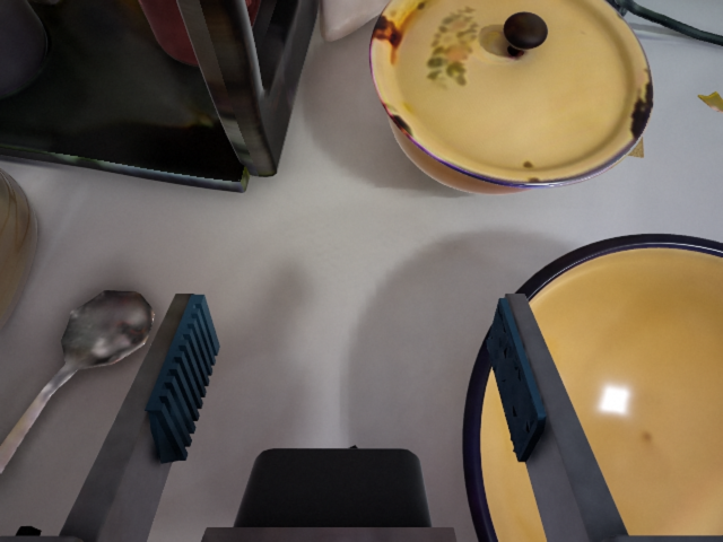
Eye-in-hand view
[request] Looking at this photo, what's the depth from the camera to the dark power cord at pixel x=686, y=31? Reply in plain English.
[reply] 14.2 inches.
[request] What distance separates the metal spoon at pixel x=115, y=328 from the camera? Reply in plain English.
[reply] Close to 10.5 inches.
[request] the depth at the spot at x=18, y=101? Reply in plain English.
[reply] Approximately 11.8 inches.
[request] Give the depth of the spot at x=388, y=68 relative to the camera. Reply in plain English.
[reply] The spot at x=388, y=68 sits about 9.9 inches away.
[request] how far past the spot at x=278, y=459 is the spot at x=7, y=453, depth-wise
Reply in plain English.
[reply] Estimated 6.7 inches.
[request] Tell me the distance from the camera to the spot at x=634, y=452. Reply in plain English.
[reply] I'd say 9.9 inches.
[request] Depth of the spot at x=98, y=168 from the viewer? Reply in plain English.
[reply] Roughly 11.7 inches from the viewpoint.
